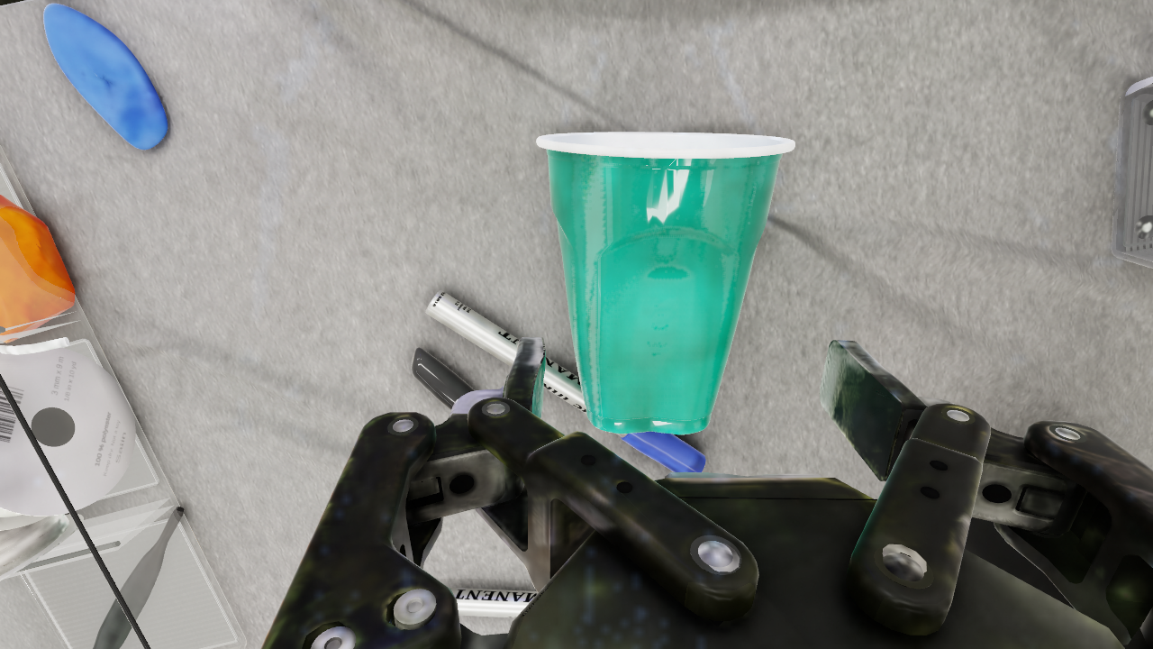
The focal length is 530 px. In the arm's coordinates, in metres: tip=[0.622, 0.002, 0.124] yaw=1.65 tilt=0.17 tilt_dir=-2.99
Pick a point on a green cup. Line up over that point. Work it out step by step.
Green cup: at (643, 369)
Spot straight below the gripper: (661, 326)
Offset right in the picture ≈ -0.005 m
Offset up in the picture ≈ -0.019 m
Picture right, in the arm's axes = (cos(yaw), sin(yaw)) = (cos(1.65), sin(1.65)) = (-0.079, 0.997)
Picture up, in the arm's axes = (-sin(yaw), cos(yaw)) = (-0.997, -0.079)
Move = offset right · picture right + offset up · picture up = -0.005 · (-0.079, 0.997) + (-0.019) · (-0.997, -0.079) = (0.019, -0.003) m
Goal = tip + move = (0.622, 0.002) + (0.019, -0.003) = (0.641, -0.001) m
Distance to move = √(0.019² + (-0.003)²) = 0.019 m
Already lined up (within 0.02 m)? 0.019 < 0.02, so yes
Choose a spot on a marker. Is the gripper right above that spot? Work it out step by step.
Marker: at (475, 333)
Spot straight below the gripper: (661, 326)
Offset right in the picture ≈ -0.084 m
Offset up in the picture ≈ -0.017 m
Picture right, in the arm's axes = (cos(yaw), sin(yaw)) = (cos(1.65), sin(1.65)) = (-0.079, 0.997)
Picture up, in the arm's axes = (-sin(yaw), cos(yaw)) = (-0.997, -0.079)
Move = offset right · picture right + offset up · picture up = -0.084 · (-0.079, 0.997) + (-0.017) · (-0.997, -0.079) = (0.024, -0.082) m
Goal = tip + move = (0.622, 0.002) + (0.024, -0.082) = (0.646, -0.080) m
Distance to move = √(0.024² + (-0.082)²) = 0.085 m
Lined up (within 0.02 m)? 0.085 ≥ 0.02, so no
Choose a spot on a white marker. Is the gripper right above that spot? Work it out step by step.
White marker: at (440, 381)
Spot straight below the gripper: (661, 326)
Offset right in the picture ≈ -0.102 m
Offset up in the picture ≈ -0.042 m
Picture right, in the arm's axes = (cos(yaw), sin(yaw)) = (cos(1.65), sin(1.65)) = (-0.079, 0.997)
Picture up, in the arm's axes = (-sin(yaw), cos(yaw)) = (-0.997, -0.079)
Move = offset right · picture right + offset up · picture up = -0.102 · (-0.079, 0.997) + (-0.042) · (-0.997, -0.079) = (0.050, -0.098) m
Goal = tip + move = (0.622, 0.002) + (0.050, -0.098) = (0.672, -0.096) m
Distance to move = √(0.050² + (-0.098)²) = 0.110 m
Lined up (within 0.02 m)? 0.110 ≥ 0.02, so no
